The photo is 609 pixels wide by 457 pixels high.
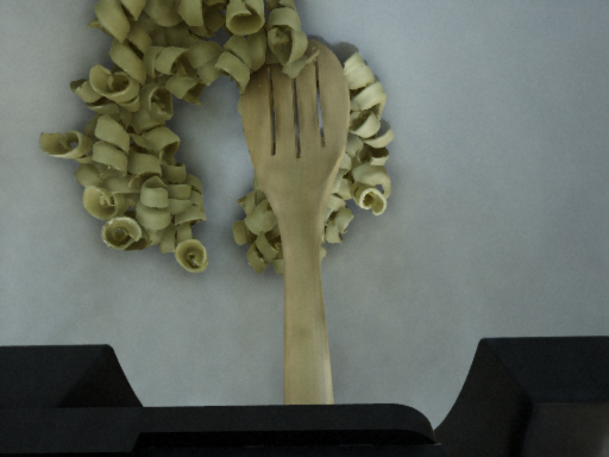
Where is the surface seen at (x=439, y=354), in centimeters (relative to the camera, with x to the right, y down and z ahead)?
(6.1, 5.7, 16.7)

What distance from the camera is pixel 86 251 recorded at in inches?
8.37

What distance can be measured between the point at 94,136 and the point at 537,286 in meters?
0.23

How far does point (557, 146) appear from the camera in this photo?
12.5 centimetres

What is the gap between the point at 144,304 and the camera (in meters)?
0.22

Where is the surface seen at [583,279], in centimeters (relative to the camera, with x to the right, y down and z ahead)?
(9.2, 1.7, 12.2)

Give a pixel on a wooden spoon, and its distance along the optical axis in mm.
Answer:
[306,191], 187 mm

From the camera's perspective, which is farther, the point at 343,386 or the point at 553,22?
the point at 343,386

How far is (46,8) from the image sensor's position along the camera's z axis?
0.17 meters

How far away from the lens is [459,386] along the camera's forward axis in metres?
0.15

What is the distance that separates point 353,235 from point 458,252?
0.247 ft

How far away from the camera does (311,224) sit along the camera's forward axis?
18.1 cm

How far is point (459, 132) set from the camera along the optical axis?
6.61 inches

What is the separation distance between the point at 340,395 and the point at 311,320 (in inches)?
1.92

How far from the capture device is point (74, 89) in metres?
0.19

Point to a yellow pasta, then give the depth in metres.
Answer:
(129, 94), 0.201 metres

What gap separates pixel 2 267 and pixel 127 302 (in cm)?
6.2

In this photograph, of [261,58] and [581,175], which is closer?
[581,175]

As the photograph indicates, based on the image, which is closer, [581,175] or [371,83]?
[581,175]
